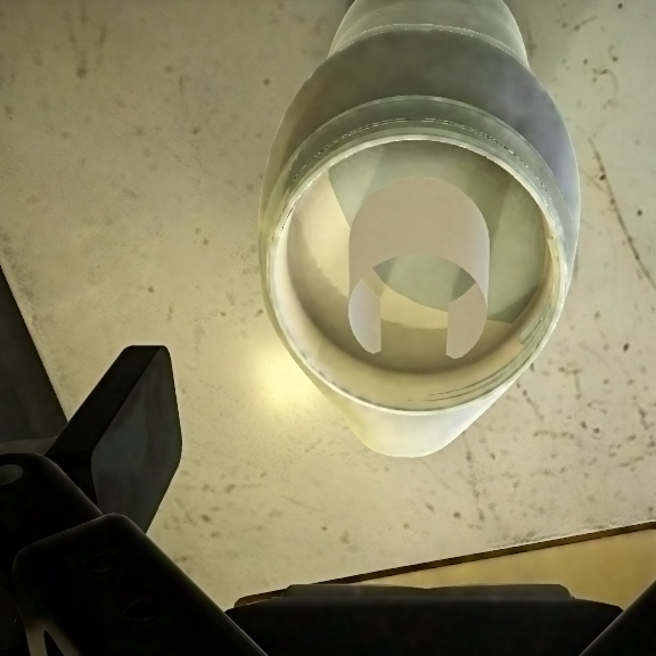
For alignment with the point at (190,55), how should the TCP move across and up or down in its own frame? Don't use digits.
Left ninety-seven millimetres, up twenty-seven millimetres
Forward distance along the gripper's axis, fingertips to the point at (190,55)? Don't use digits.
Two hundred thirty millimetres
